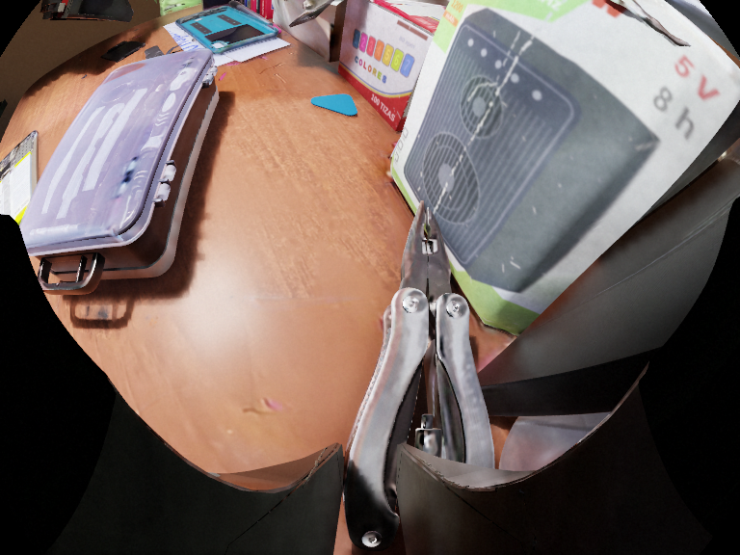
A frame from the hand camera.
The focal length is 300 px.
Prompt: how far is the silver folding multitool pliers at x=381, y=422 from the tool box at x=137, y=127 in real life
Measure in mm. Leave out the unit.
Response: 172

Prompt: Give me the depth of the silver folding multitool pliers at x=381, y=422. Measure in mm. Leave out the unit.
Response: 93

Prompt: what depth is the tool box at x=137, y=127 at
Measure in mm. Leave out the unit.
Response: 102

